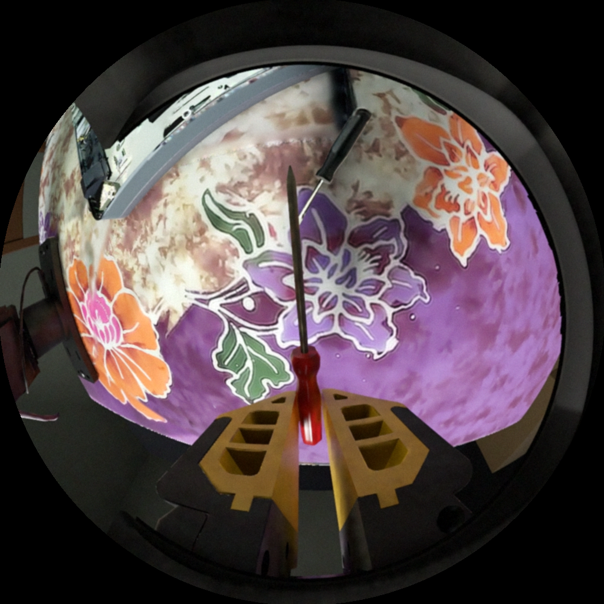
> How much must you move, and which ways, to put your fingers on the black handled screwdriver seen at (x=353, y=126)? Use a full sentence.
The end effector reaches the black handled screwdriver seen at (x=353, y=126) with its fingertips after moving 2.3 centimeters right, 12.7 centimeters up and 3.2 centimeters forward.
